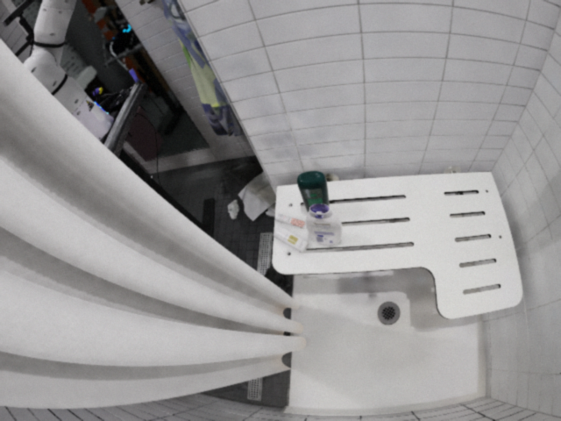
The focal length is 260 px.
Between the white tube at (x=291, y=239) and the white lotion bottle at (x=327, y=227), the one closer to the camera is the white lotion bottle.
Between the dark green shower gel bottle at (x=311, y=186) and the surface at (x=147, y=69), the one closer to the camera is the dark green shower gel bottle at (x=311, y=186).
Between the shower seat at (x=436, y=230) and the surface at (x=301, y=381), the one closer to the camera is the shower seat at (x=436, y=230).
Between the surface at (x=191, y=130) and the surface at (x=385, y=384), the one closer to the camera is the surface at (x=385, y=384).
